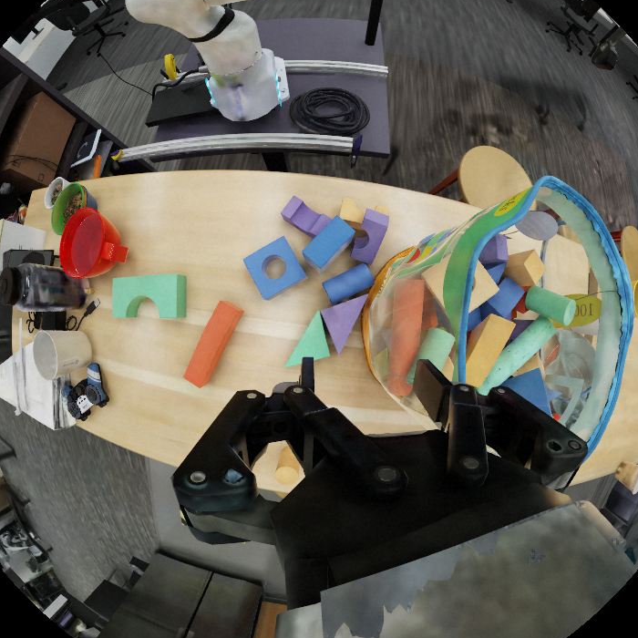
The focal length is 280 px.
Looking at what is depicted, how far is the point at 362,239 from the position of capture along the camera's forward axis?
1.452 feet

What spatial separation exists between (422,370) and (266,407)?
9.0 centimetres

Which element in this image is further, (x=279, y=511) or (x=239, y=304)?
(x=239, y=304)

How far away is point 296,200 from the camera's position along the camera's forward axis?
42.3 centimetres

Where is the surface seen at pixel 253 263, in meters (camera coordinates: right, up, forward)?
(-0.102, 0.086, 0.429)

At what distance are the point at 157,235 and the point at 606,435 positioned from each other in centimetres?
125.7

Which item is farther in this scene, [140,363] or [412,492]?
[140,363]

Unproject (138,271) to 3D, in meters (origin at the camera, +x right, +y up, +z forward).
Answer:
(-0.350, 0.090, 0.470)

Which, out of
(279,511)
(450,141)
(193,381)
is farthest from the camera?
(450,141)

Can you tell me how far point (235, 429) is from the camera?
85mm

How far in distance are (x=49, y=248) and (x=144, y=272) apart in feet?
1.17

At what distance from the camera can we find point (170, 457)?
48.5 centimetres

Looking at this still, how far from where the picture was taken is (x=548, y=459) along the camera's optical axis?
65 millimetres

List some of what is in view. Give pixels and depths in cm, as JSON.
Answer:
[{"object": "green cylinder block", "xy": [533, 302], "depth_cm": 32.6}, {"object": "green arch block", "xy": [172, 287], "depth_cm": 43.3}, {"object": "dark water bottle", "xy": [50, 294], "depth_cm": 35.7}, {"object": "red long block", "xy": [207, 355], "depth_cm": 43.5}, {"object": "white cup", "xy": [60, 347], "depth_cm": 37.4}, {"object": "white paper sheets", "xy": [21, 378], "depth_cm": 41.2}]

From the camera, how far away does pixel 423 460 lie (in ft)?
0.25

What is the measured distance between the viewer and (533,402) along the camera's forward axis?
0.938 feet

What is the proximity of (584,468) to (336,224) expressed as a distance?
93.5 centimetres

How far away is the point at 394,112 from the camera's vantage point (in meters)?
1.45
